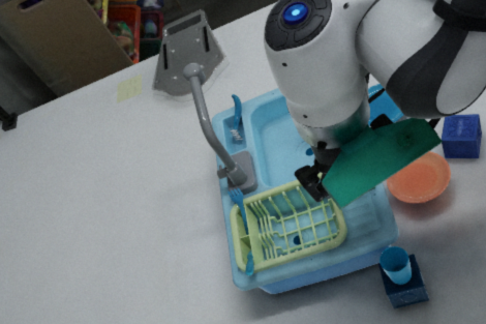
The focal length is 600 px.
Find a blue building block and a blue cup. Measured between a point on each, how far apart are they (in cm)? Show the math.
Blue building block: at (462, 143), depth ≈ 97.0 cm
Blue cup: at (391, 264), depth ≈ 88.5 cm
Difference in the image plane ≈ 23.3 cm
Depth difference = 97.0 - 88.5 = 8.5 cm
Distance = √(difference in the image plane² + depth difference²) = √(23.3² + 8.5²) = 24.8 cm
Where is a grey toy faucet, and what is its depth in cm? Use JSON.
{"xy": [237, 176], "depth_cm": 101.3}
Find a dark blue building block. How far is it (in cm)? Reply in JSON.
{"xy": [399, 298], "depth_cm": 89.1}
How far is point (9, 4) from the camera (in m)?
1.76
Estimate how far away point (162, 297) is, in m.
1.11
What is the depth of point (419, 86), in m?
0.54
